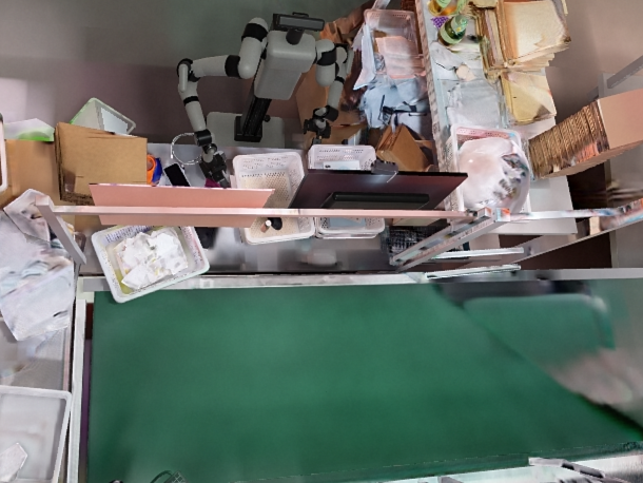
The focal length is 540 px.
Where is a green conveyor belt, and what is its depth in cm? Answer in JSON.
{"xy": [265, 347], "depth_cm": 232.2}
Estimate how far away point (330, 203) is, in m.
1.68
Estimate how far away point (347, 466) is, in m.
2.26
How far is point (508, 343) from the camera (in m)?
2.57
